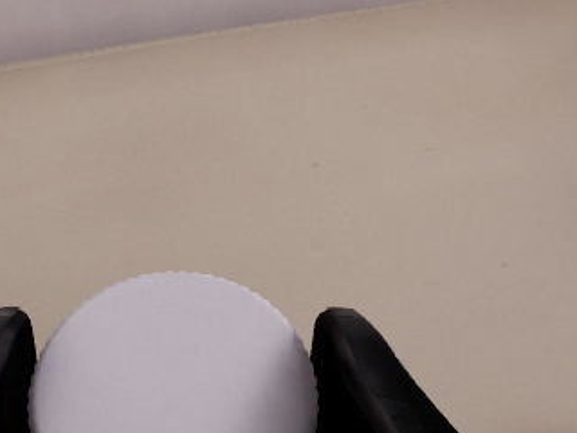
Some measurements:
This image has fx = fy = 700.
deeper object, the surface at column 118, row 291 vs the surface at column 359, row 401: the surface at column 118, row 291
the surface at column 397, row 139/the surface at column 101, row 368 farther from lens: the surface at column 397, row 139
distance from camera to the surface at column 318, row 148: 41.6 cm
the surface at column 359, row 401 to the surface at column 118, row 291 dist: 4.0 cm
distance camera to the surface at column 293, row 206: 38.2 cm
